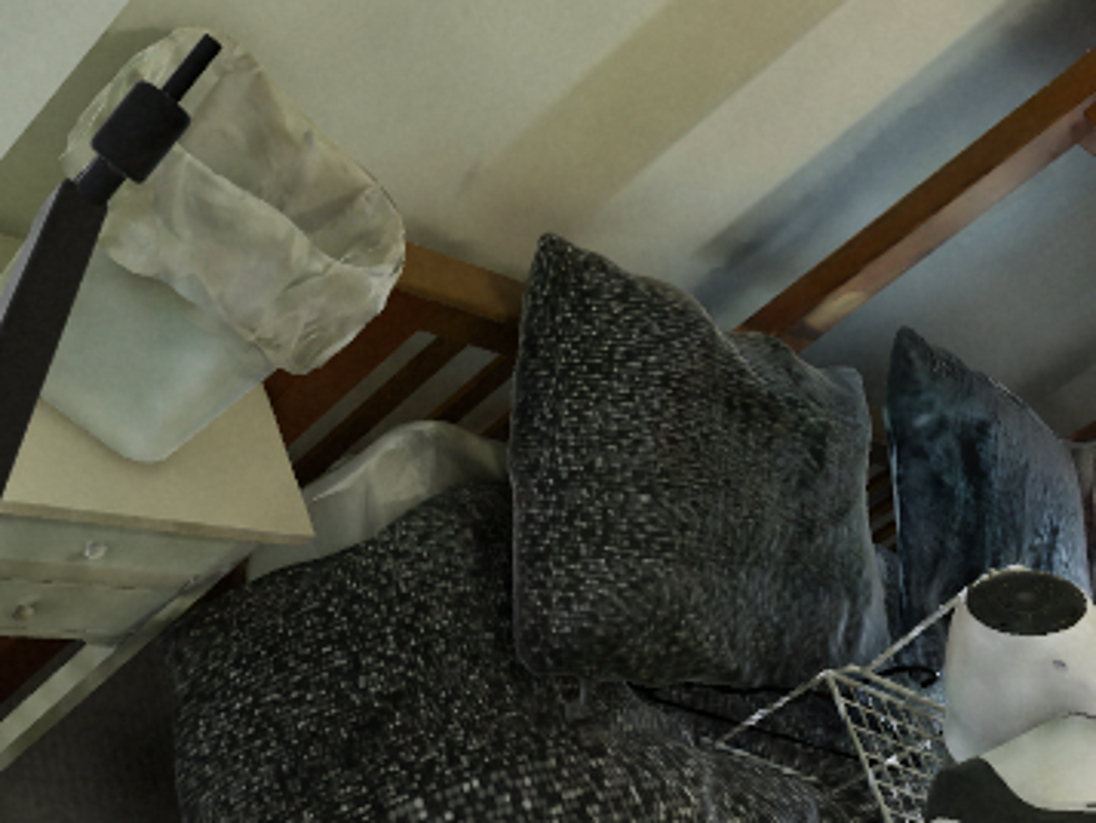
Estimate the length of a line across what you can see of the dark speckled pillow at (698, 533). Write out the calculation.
Physical size ≈ 37.5 cm
Opposite edges: (698, 301), (698, 681)
Size in the image = 681 - 301 = 380 px
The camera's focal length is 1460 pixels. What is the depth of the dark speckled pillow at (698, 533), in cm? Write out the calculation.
Distance from the camera = focal length × physical size / size in the image = 1460 × 37.5 / 380 = 144.1 cm
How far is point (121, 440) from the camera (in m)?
1.25
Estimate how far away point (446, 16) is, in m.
1.35
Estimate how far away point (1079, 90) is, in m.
1.52
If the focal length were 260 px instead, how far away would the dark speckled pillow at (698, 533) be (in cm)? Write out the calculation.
Distance from the camera = focal length × physical size / size in the image = 260 × 37.5 / 380 = 25.7 cm
